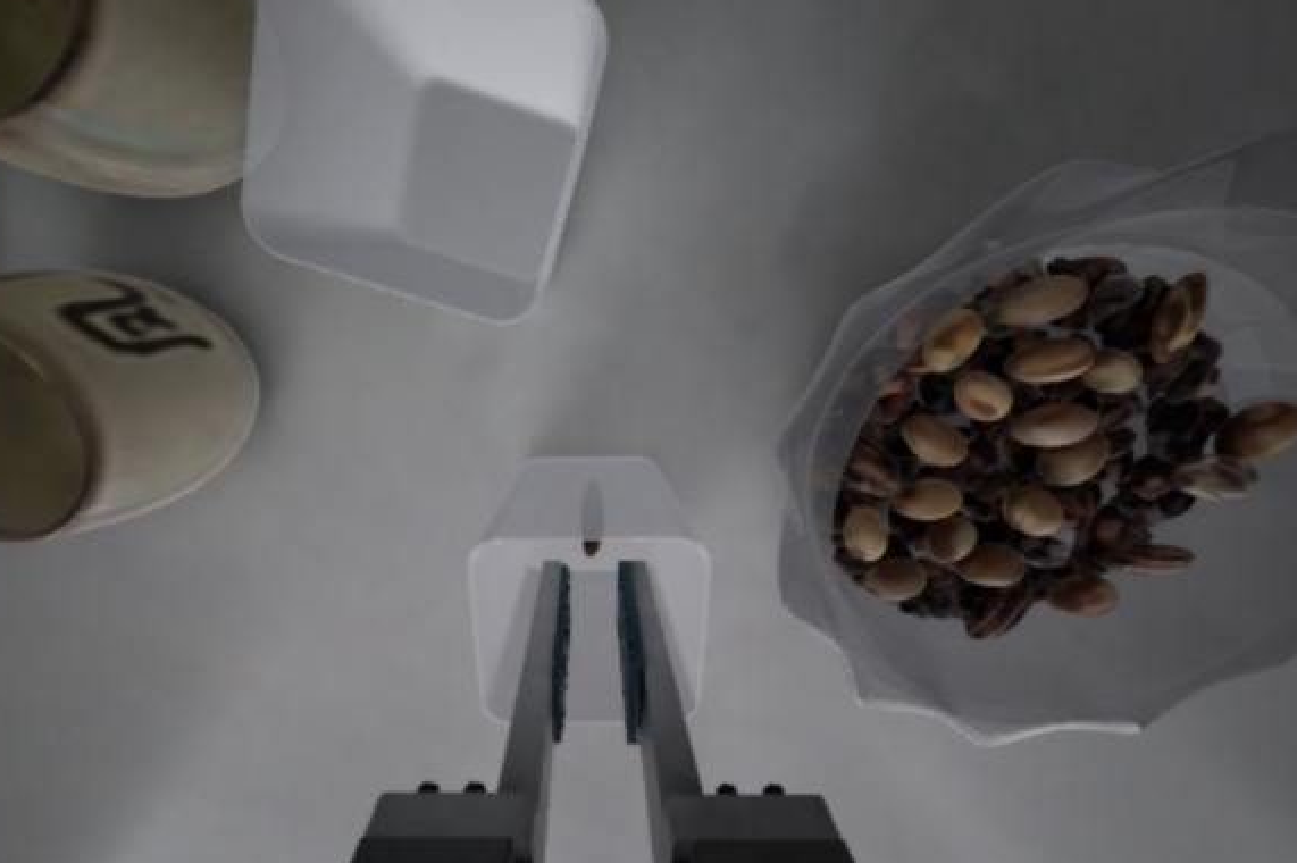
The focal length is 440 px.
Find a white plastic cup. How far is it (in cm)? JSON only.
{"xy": [362, 37], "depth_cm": 10.8}
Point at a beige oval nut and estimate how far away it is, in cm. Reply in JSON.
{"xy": [1032, 509], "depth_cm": 13.9}
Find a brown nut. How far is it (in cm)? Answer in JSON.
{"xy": [1168, 321], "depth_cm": 12.5}
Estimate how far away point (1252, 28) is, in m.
0.135
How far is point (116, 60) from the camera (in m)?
0.090
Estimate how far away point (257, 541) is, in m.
0.187
